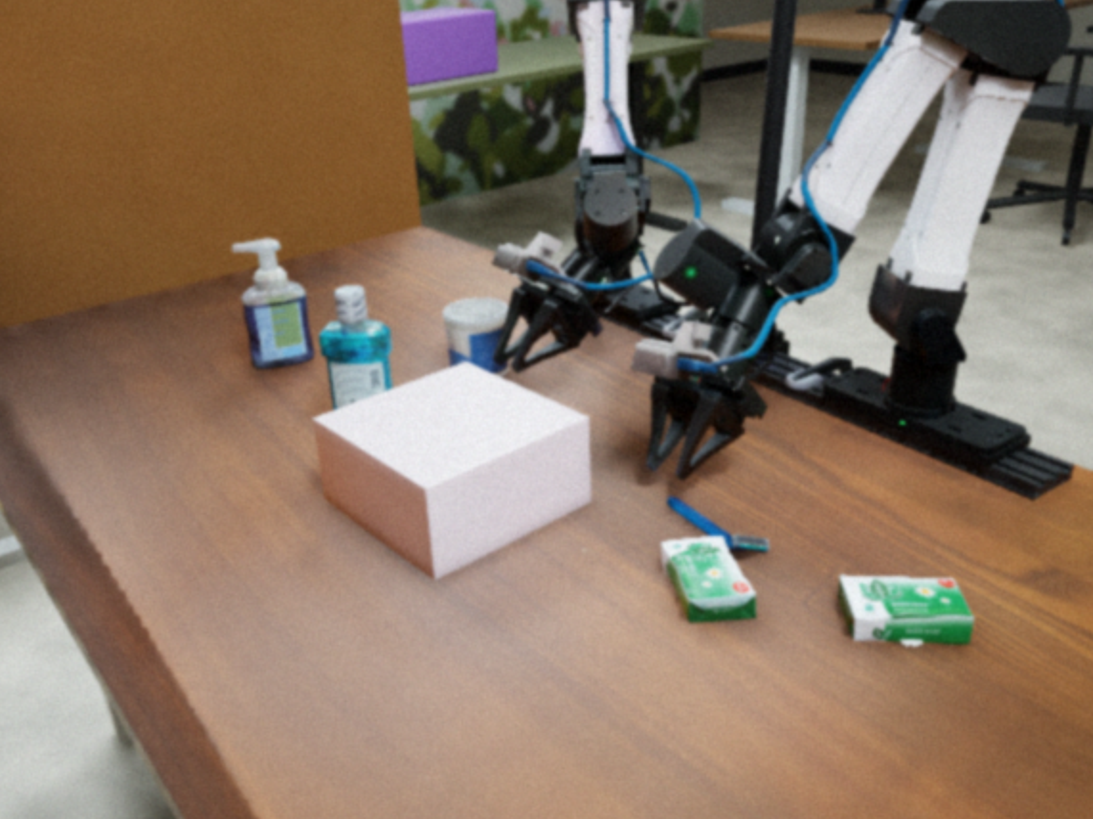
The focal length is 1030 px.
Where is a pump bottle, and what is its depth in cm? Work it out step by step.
Position in the image: (263, 312)
Edge pixels: (272, 291), (284, 367)
Span in pixels = √((284 − 272)² + (367 − 291)²) = 77 px
Actual span ≈ 10.3 cm
Distance from the camera = focal length × actual span / span in pixels = 1030 × 10.3 / 77 = 137.8 cm
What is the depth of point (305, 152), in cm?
172.1
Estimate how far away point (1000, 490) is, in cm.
97.5
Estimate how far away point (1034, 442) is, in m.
2.527
